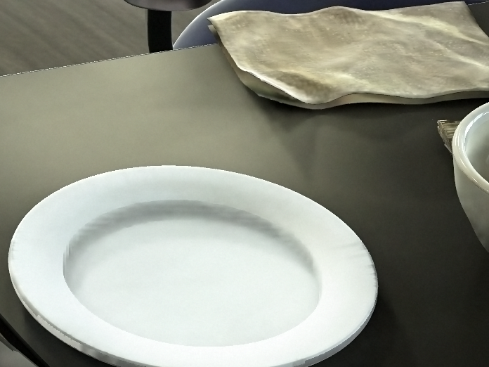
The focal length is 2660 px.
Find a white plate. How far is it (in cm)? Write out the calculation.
Position in the image: (153, 265)
Edge pixels: (8, 255), (377, 292)
Apparent size = √((377 - 8)² + (292 - 255)²) = 371 px
Physical size ≈ 19.3 cm
Depth = focal length × physical size / apparent size = 2660 × 19.3 / 371 = 138.4 cm
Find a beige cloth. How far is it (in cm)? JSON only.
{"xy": [369, 42], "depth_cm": 161.9}
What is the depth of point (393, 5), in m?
2.109
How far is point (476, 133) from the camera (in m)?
1.436
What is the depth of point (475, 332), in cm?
137.9
